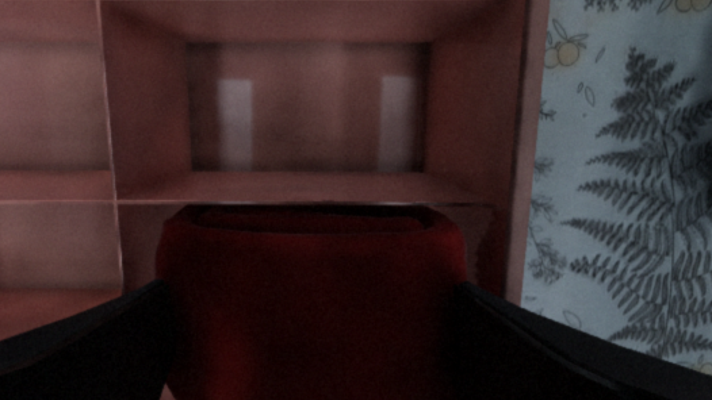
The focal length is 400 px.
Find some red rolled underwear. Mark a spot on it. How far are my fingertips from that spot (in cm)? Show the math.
Where the fingertips would meet: at (310, 271), depth: about 11.7 cm
Red rolled underwear: at (333, 330), depth: about 10.1 cm
Forward = object depth - fingertip depth = 10.1 - 11.7 = -1.6 cm
Right of the fingertips: about 0.6 cm
Down from the fingertips: about 1.2 cm
Total distance = sqrt(forward^2 + right^2 + down^2) = sqrt((-1.6)^2 + 0.6^2 + 1.2^2) = 2.1 cm
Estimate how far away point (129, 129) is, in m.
0.130
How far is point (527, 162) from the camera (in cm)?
10.2
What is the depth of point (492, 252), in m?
0.121
